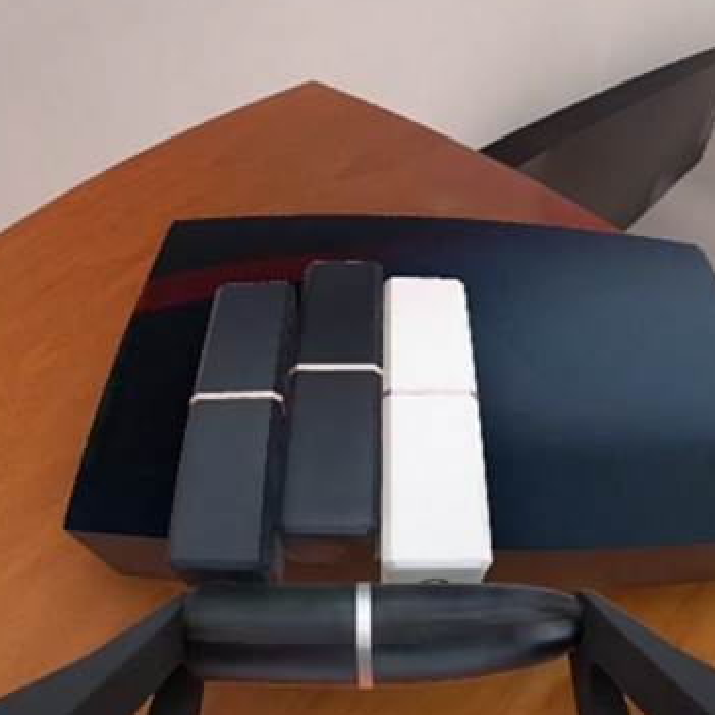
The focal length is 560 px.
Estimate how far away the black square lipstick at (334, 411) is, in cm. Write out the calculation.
True size ~ 2.0 cm
Opposite edges: (285, 411), (380, 412)
Apparent size = sqrt((380 - 285)**2 + (412 - 411)**2) = 95 px
Distance = focal length * true size / apparent size = 560 * 2.0 / 95 = 11.8 cm
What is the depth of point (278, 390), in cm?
11.8
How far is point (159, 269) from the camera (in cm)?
16.7
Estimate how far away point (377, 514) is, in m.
0.105
